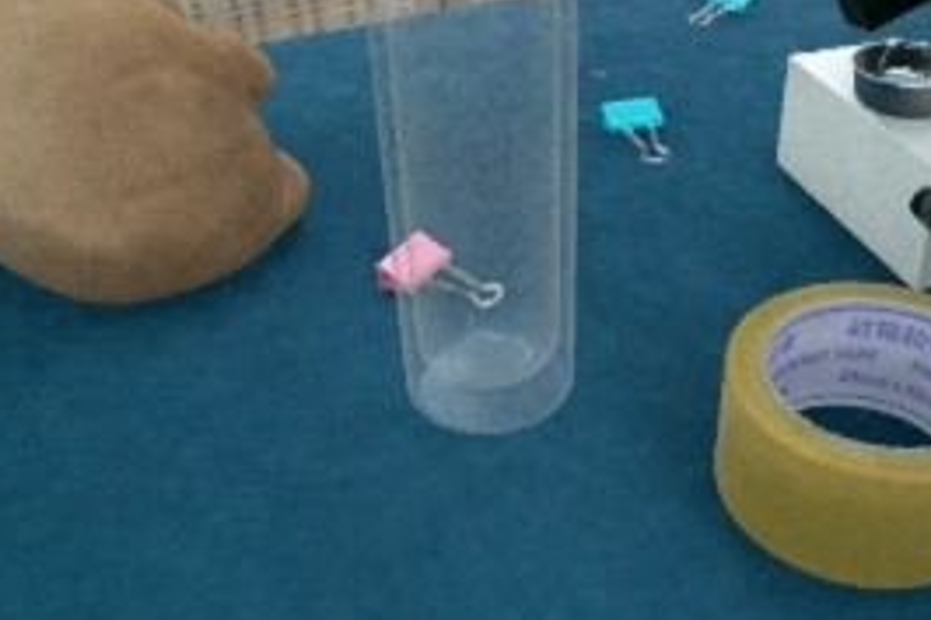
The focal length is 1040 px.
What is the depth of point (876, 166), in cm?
46.3
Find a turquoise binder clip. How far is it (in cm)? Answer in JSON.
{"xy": [628, 117], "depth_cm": 57.9}
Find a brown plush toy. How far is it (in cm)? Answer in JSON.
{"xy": [176, 194], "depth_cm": 42.4}
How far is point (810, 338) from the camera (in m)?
0.373
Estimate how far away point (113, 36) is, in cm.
42.1
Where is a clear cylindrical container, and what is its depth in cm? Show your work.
Position in the image: (488, 127)
Opposite edges: (381, 168), (576, 168)
Apparent span = 576 - 381 = 195 px
Actual span ≈ 6.3 cm
Depth = focal length · actual span / apparent span = 1040 · 6.3 / 195 = 33.6 cm
